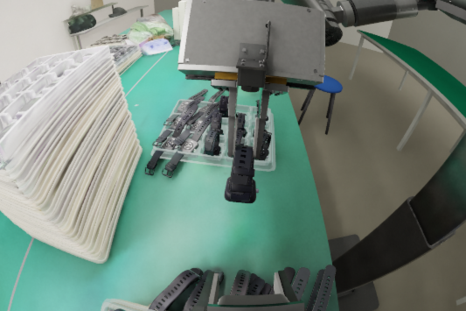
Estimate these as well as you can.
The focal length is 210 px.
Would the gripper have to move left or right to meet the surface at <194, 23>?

left

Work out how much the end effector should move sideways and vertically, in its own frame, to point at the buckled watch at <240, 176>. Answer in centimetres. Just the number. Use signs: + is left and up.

(0.4, 6.5)

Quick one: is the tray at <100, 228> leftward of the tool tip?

yes

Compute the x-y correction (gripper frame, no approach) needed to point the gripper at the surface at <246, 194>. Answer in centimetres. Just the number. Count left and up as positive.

(-0.2, 4.5)

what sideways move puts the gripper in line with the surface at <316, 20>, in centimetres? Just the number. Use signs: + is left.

-7.7

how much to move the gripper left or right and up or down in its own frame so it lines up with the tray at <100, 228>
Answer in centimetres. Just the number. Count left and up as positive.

(24.6, -5.2)

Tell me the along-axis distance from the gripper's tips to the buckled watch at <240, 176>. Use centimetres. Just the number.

8.4

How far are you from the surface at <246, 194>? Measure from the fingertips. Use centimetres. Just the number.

9.8

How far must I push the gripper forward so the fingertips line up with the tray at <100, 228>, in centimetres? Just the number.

16.0

